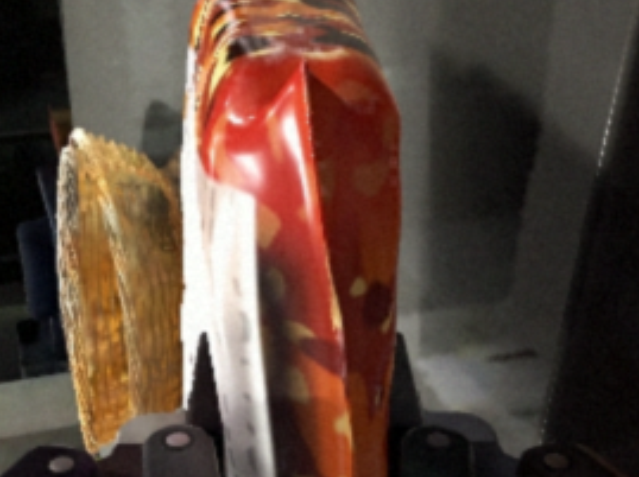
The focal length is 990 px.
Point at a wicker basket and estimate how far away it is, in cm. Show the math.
Position in the image: (96, 371)
Edges: (62, 302), (118, 294)
Apparent size = √((118 − 62)² + (302 − 294)²) = 57 px
True size ≈ 3.3 cm
Distance = focal length × true size ÷ apparent size = 990 × 3.3 ÷ 57 = 57.3 cm
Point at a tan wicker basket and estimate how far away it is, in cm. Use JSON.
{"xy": [162, 371], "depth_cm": 63.5}
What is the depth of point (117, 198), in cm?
61.3
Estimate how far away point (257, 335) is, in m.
0.161
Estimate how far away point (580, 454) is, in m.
0.160
